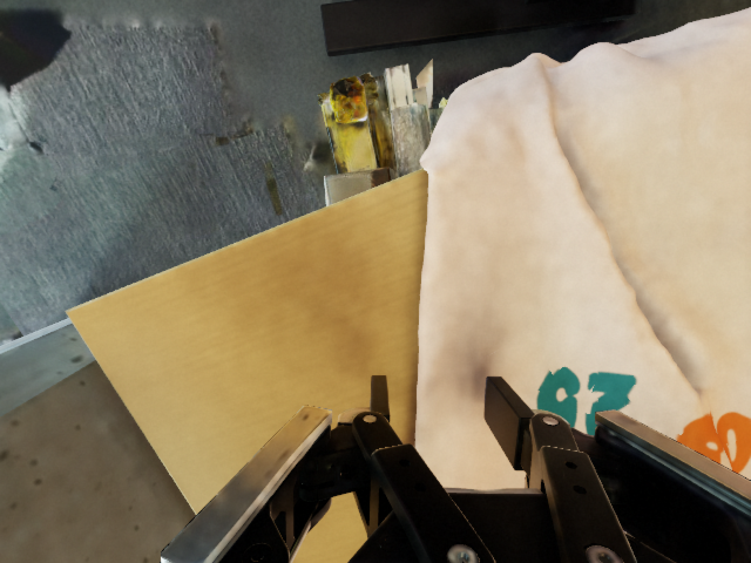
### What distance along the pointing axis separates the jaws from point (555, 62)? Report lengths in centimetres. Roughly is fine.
3

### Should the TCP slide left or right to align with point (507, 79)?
right

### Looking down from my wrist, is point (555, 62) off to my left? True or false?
false

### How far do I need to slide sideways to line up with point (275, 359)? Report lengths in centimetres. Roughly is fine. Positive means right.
-8

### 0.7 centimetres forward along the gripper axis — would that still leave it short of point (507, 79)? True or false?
true

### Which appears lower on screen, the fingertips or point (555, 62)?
the fingertips

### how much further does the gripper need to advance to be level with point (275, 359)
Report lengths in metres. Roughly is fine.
0.02

